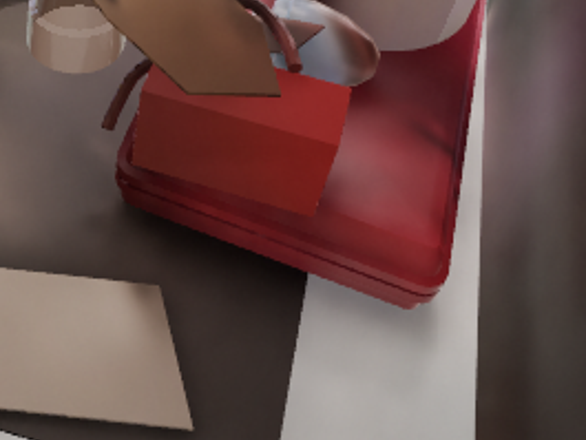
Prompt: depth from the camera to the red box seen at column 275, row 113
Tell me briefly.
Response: The depth is 0.330 metres.

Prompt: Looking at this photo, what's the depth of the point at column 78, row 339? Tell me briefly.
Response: 0.353 metres.

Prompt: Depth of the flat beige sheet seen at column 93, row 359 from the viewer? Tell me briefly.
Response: About 0.349 metres.

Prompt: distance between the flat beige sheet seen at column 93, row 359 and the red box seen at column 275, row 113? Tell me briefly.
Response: My estimate is 0.110 metres.

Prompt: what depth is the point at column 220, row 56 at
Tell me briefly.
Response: 0.339 metres or so.

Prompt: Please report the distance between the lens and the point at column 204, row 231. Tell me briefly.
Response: The point at column 204, row 231 sits about 0.389 metres away.

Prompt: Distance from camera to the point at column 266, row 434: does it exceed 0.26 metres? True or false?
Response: True.

